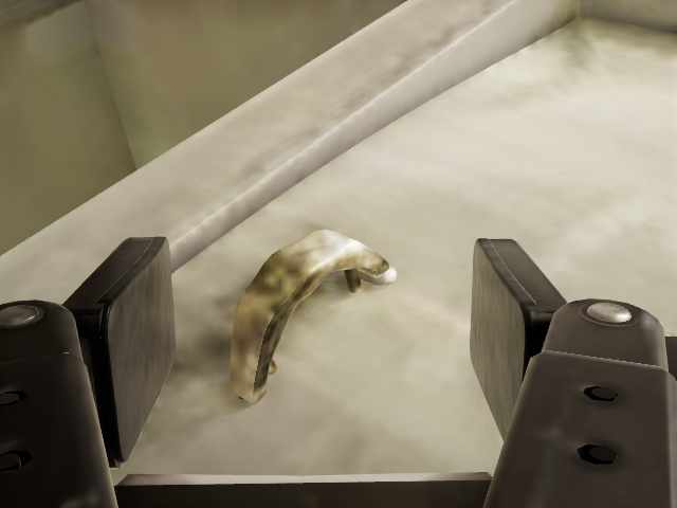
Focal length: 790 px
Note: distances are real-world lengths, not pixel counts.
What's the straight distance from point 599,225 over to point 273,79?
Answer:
314 mm
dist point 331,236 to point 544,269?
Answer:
48 mm
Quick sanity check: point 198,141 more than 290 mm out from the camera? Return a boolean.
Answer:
false
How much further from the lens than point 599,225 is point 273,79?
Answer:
282 mm
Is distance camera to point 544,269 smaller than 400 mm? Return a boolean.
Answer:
true
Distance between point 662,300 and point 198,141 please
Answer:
126 mm
